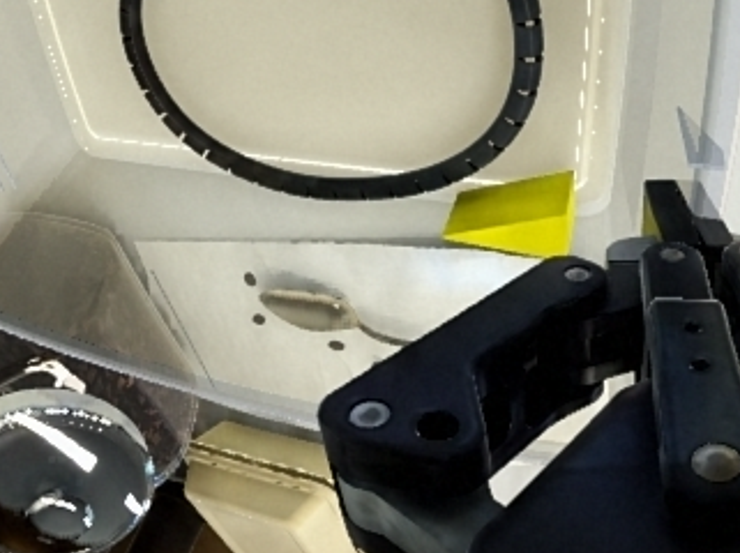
> Estimate the true distance between the yellow wedge at pixel 549,222 and pixel 372,468. [cm] Leave out the unit.
18.0
> Distance of the yellow wedge at pixel 549,222 from the lens? [cm] Leave out the unit.
24.9
> How much more depth does pixel 287,459 have than pixel 515,544? [cm] Leave out the unit.
43.3
> What's the depth to pixel 519,190? [cm] Leave out the unit.
27.0
> Find the depth of pixel 704,328. [cm] Leave out the unit.
8.8
> How far off is pixel 718,489 from whoever took this picture? [cm] Leave out the unit.
6.4
> which one is more distant pixel 56,392 or pixel 372,468
pixel 56,392
